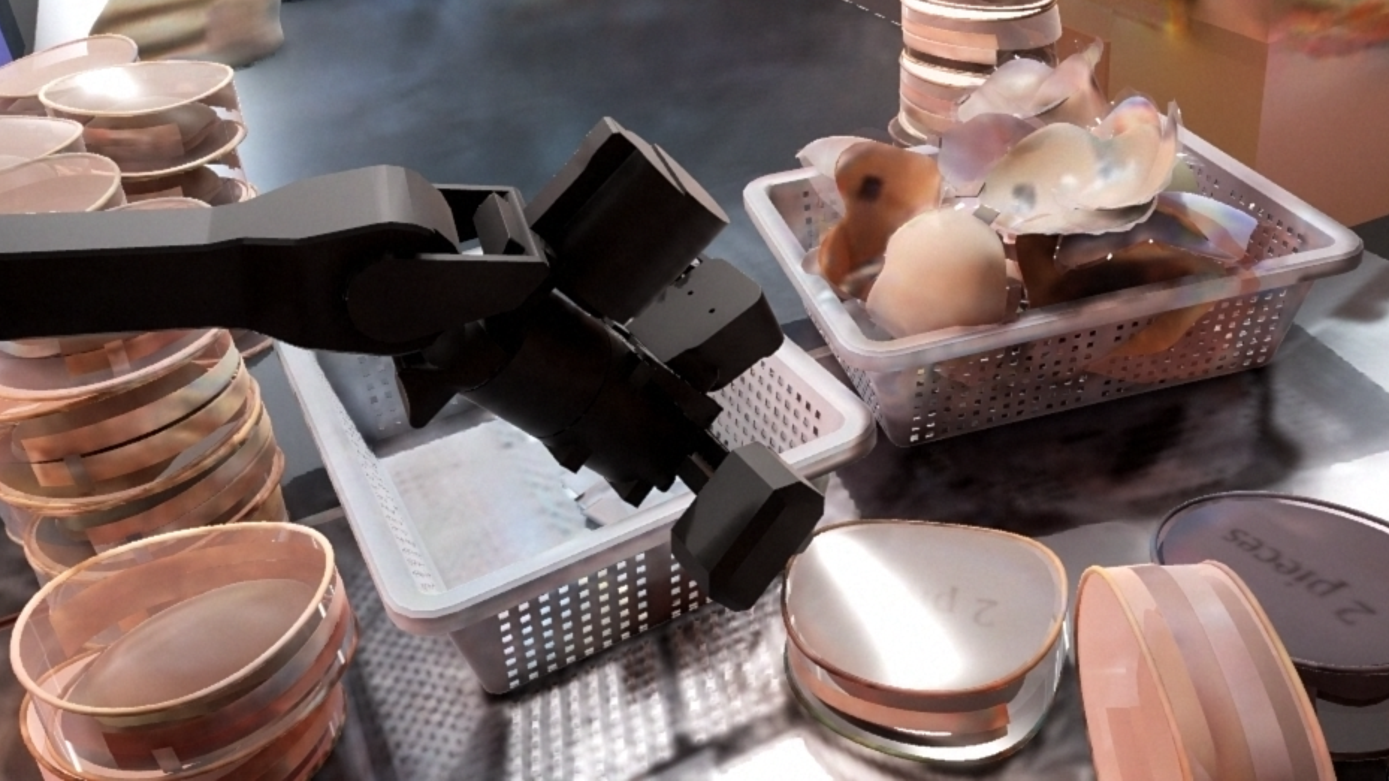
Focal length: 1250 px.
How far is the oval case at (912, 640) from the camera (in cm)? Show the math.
Real size ≈ 15.5 cm
Endpoints: (786, 628), (1065, 656)
Size in the image = √((1065 − 786)² + (656 − 628)²) = 280 px
Depth = focal length × real size / size in the image = 1250 × 15.5 / 280 = 69.2 cm
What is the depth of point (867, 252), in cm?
92.3
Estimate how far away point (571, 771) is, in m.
0.713
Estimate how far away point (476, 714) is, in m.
0.757
